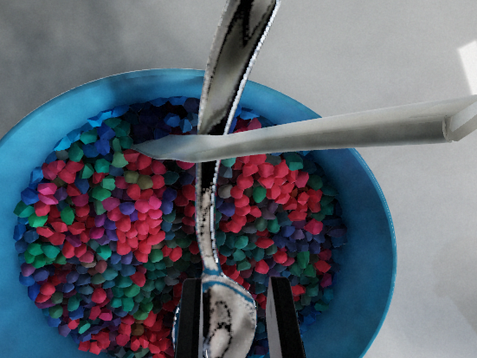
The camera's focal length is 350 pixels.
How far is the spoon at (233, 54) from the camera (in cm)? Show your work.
Real size ≈ 1.4 cm
Endpoints: (211, 45), (254, 63)
Size in the image = sqrt((254 - 211)^2 + (63 - 45)^2) = 47 px
Distance from the camera = focal length * real size / size in the image = 350 * 1.4 / 47 = 10.4 cm
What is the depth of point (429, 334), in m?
0.240
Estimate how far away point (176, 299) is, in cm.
17.8
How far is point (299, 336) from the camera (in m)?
0.098
